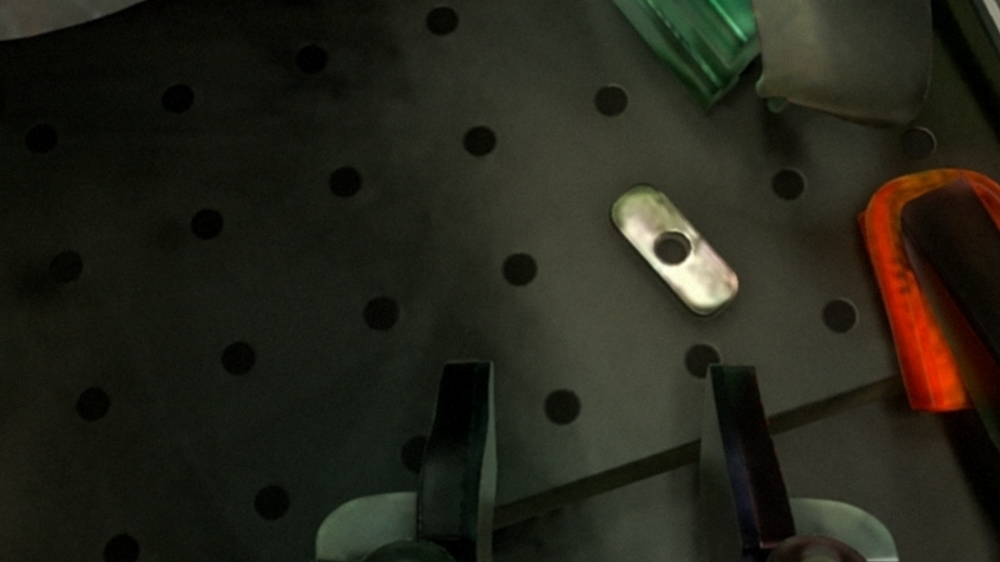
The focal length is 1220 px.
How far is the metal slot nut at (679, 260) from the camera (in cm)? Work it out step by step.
True size: about 2.7 cm
Opposite edges: (620, 195), (724, 308)
Apparent size = sqrt((724 - 620)^2 + (308 - 195)^2) = 154 px
Distance = focal length * true size / apparent size = 1220 * 2.7 / 154 = 21.4 cm
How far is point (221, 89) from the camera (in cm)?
22.8
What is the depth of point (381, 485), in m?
0.206
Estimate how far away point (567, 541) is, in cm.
21.6
